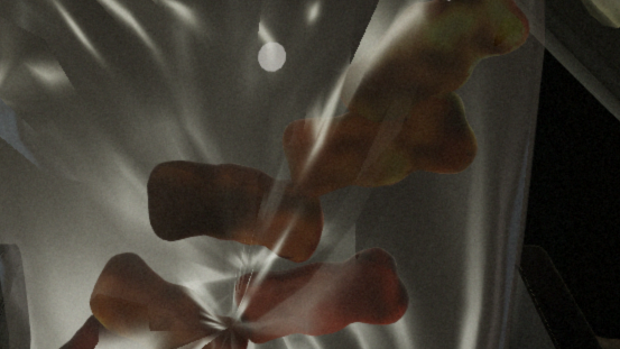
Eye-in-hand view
<question>In terms of depth, which comes first from the camera: the surface at <586, 291> or the surface at <601, 0>?</question>
<answer>surface at <601, 0></answer>
<question>what depth is the surface at <544, 73> at
(in centimeters) Round it. Number only.</question>
<answer>25</answer>
<question>Depth to the surface at <562, 247>, please. (in centimeters) Round it. Number only.</question>
<answer>27</answer>
<question>distance camera the surface at <574, 136>
(in centimeters) Round it. Number only.</question>
<answer>26</answer>
